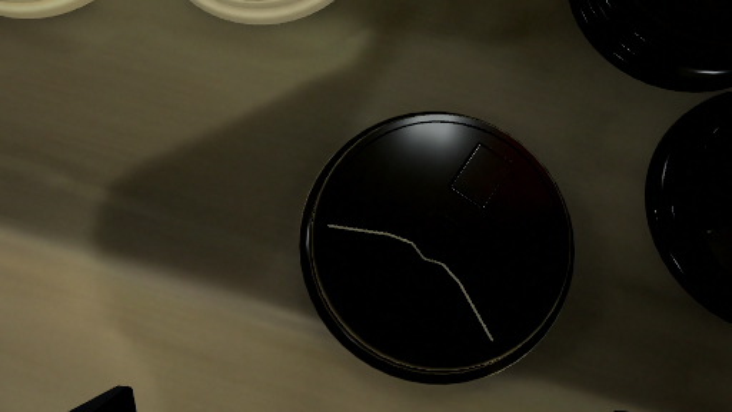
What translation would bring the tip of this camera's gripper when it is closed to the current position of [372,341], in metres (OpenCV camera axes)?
(0.001, -0.004, 0.047)

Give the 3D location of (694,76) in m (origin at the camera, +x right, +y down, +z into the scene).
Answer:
(0.122, -0.048, 0.186)

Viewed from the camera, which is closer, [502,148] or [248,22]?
[502,148]

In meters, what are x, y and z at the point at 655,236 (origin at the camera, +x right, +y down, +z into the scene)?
(0.106, 0.011, 0.183)

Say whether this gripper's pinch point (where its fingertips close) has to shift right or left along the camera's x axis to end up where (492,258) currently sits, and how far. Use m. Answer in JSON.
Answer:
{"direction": "right", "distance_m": 0.039}

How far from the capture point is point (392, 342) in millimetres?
160

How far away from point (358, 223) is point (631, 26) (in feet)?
0.415

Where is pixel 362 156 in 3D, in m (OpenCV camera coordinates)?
(-0.001, -0.016, 0.164)

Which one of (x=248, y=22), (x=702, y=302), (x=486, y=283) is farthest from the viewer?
(x=248, y=22)

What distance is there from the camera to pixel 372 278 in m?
0.166

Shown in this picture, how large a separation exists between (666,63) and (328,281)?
0.149 meters

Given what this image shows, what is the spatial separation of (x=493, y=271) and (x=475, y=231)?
14 millimetres

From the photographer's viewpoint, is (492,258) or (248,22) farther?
(248,22)

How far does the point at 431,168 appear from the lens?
0.163 metres

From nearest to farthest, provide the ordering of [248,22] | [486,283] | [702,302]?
[486,283], [702,302], [248,22]

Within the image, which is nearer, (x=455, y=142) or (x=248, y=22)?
(x=455, y=142)

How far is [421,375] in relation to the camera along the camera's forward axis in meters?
0.160

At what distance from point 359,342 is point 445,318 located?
0.095 ft

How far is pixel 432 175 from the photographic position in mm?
162

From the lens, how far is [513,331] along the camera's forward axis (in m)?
0.152

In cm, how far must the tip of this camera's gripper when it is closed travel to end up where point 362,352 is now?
5.8

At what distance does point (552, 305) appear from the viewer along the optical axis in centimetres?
15.2

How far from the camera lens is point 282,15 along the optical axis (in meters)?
0.202

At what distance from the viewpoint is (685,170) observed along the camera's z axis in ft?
0.572

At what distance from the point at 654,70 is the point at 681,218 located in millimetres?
57
